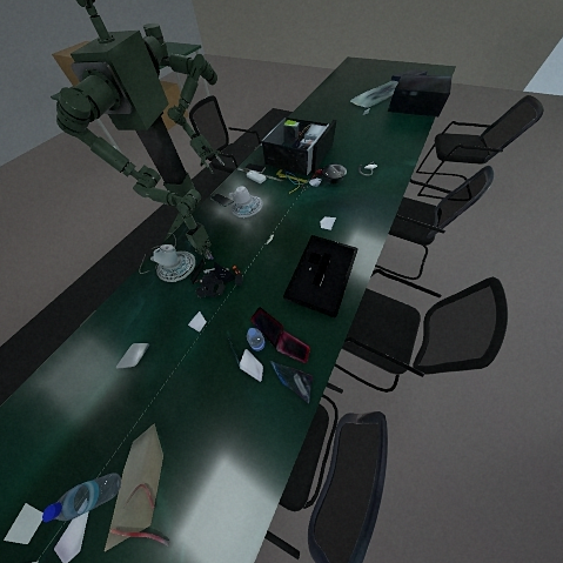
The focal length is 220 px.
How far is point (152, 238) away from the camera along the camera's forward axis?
2432 mm

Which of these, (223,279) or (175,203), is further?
(223,279)

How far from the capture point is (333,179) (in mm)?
1547

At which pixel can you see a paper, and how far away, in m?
(19, 527), 0.709 m

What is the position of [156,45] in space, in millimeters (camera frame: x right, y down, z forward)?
(-679, -1277, 1197)

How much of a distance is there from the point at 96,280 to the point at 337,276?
7.930ft

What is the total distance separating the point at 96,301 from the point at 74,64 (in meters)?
1.84

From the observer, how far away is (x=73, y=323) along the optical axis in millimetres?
1918

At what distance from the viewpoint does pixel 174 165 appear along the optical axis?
55.40 inches

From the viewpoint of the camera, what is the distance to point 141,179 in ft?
3.43

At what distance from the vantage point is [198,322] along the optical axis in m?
1.09

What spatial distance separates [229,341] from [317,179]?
1307mm

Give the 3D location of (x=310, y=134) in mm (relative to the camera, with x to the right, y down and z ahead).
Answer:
(221, -1084, 1660)

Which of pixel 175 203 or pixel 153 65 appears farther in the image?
pixel 153 65

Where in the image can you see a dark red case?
[288,344]

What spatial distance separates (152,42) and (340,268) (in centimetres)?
158.0

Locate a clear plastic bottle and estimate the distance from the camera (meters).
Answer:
(80, 503), 0.608 meters

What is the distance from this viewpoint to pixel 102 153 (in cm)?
94.2

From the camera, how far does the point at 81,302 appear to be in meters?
2.03

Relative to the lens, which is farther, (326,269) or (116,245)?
(116,245)

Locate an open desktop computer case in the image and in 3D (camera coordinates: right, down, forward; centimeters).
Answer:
(295, 136), at (11.6, -115.9, 180.0)

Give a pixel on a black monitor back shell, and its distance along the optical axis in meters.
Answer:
[315,282], 1.153 meters
